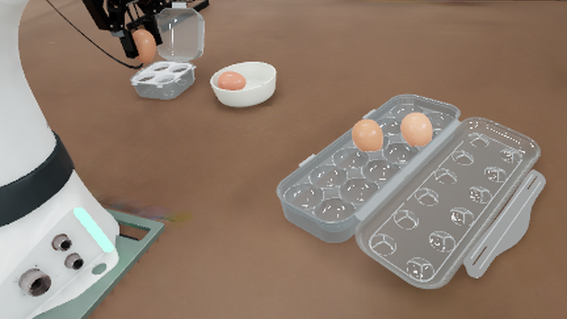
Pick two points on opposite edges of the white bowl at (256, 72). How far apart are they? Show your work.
True span ~ 10.9 cm
Opposite edges: (213, 89), (275, 79)
Span in the image = sqrt((275 - 213)**2 + (89 - 79)**2) = 63 px
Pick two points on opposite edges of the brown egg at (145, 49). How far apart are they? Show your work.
True span ~ 5.6 cm
Opposite edges: (142, 28), (148, 62)
Span in the image = sqrt((148 - 142)**2 + (62 - 28)**2) = 35 px
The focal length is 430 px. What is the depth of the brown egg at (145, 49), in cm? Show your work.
Depth = focal length * true span / span in the image = 430 * 5.6 / 35 = 68.8 cm
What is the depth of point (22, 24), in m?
1.37
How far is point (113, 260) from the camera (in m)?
0.49
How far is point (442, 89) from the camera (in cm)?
73.5
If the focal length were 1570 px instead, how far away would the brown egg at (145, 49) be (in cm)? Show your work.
Depth = focal length * true span / span in the image = 1570 * 5.6 / 35 = 251.2 cm
